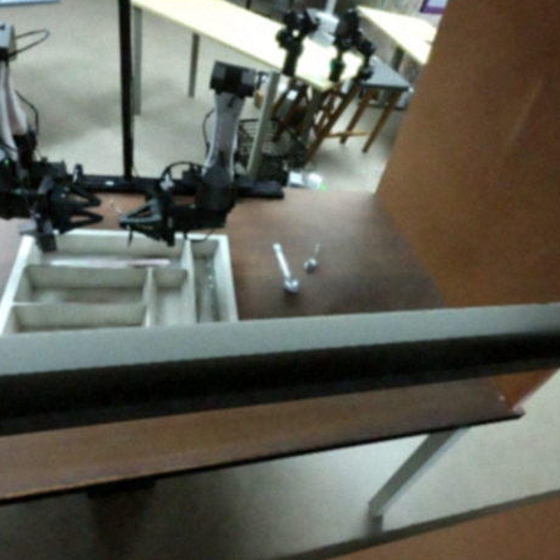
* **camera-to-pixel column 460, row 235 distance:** 110 centimeters
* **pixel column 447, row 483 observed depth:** 163 centimeters
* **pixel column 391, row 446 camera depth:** 168 centimeters
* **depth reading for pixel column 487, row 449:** 175 centimeters
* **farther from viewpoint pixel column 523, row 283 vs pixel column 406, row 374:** Pixel column 523, row 283
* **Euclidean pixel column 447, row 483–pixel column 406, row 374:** 138 centimeters
